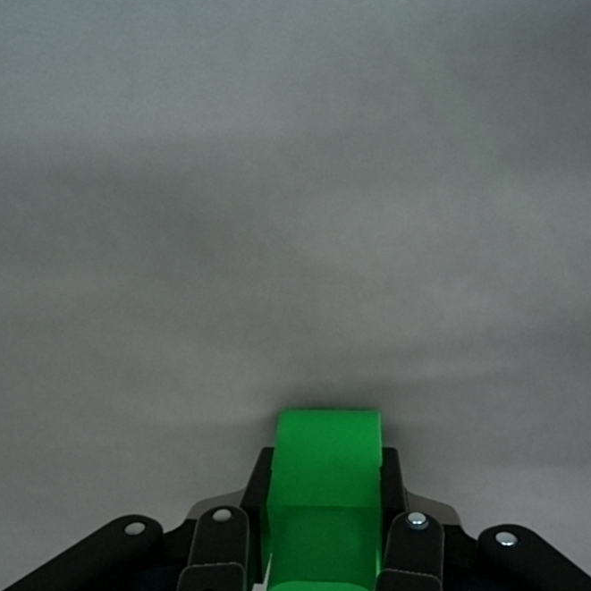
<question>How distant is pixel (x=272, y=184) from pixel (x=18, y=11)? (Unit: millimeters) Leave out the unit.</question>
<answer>63</answer>
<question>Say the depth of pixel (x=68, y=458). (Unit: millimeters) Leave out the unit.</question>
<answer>190</answer>
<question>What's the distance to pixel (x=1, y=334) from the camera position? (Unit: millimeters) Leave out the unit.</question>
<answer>164</answer>
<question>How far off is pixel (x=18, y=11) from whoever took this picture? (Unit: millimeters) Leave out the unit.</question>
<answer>120</answer>
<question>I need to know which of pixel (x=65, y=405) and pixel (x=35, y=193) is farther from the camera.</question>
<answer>pixel (x=65, y=405)</answer>
